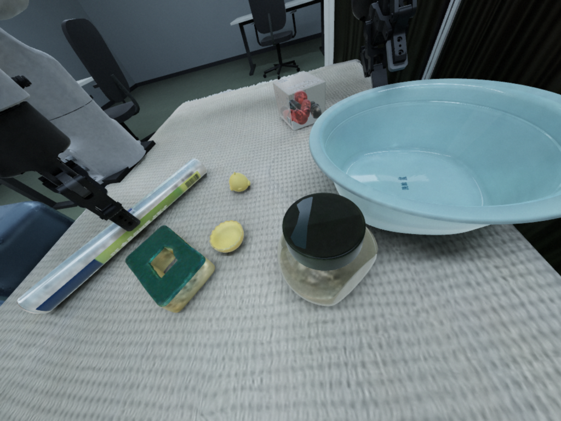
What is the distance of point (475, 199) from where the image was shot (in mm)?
233

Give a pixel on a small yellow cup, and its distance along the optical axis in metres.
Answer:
[229, 241], 0.268 metres

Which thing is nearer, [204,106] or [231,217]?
[231,217]

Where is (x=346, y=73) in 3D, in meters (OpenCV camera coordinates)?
(0.217, -0.450, 0.601)

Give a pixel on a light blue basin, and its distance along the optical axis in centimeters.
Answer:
(374, 145), 32.0 centimeters

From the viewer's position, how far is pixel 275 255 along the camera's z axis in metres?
0.244

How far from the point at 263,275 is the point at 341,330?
10.2cm

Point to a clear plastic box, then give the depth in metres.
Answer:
(294, 91), 0.374 metres

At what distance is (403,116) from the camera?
29.1 centimetres

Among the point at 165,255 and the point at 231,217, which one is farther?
the point at 231,217

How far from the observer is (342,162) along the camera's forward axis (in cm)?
31.0

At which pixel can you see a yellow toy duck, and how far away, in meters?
[240,180], 0.315 meters

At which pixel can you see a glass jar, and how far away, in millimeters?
[338, 281], 141 millimeters

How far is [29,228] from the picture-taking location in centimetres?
41.9

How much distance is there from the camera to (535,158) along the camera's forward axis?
19.1cm

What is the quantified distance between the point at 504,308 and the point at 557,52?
0.525m

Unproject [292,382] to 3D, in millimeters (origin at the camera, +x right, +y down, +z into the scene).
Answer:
(11, 153, 164)

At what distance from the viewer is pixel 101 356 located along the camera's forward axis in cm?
21.0

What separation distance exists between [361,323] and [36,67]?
651 millimetres

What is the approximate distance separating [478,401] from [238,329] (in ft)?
0.667

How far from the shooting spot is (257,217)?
0.953ft

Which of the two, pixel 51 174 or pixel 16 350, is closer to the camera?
pixel 51 174
